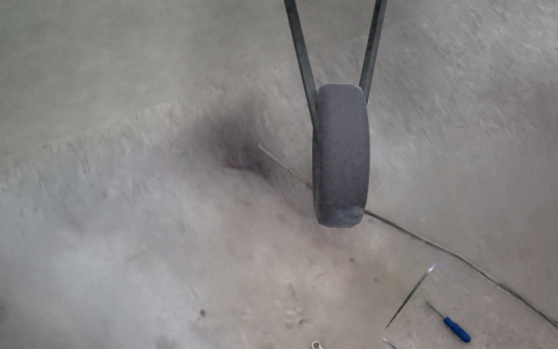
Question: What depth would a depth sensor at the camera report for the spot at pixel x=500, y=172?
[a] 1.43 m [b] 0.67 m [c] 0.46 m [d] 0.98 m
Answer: a

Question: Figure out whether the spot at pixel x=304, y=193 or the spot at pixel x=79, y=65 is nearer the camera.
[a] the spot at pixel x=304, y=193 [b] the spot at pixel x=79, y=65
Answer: a

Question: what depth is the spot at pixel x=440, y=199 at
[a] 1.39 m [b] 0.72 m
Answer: a

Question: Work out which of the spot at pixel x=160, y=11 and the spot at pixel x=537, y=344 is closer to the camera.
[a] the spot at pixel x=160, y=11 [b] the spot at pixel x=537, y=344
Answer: b

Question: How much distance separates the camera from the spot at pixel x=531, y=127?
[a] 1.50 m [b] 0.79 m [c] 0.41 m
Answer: a

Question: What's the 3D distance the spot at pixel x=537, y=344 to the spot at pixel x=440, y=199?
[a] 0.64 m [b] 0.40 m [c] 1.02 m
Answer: b

